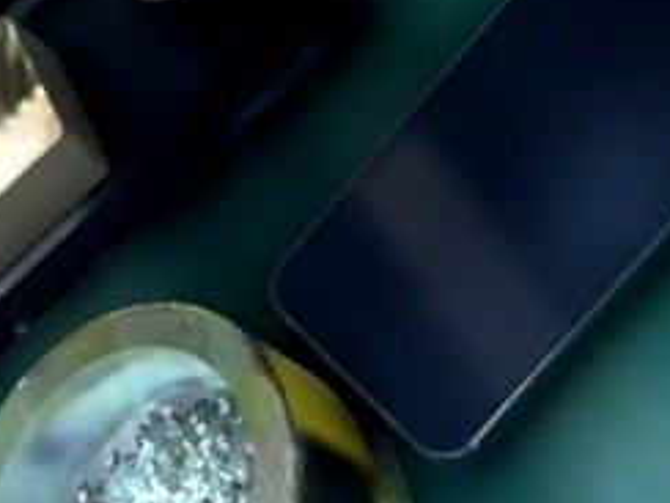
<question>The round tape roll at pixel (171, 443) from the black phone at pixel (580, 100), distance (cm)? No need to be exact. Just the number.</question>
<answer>12</answer>
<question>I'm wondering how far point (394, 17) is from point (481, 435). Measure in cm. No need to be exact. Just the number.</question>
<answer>12</answer>
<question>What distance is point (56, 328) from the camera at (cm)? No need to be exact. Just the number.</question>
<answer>39</answer>
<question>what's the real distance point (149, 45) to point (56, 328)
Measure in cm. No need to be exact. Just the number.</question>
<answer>9</answer>
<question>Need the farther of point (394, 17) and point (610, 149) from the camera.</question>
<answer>point (394, 17)</answer>
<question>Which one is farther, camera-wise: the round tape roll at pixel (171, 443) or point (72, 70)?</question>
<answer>point (72, 70)</answer>
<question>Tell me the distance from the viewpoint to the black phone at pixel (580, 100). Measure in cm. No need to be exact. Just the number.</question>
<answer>32</answer>
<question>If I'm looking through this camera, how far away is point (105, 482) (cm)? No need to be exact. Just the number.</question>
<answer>34</answer>
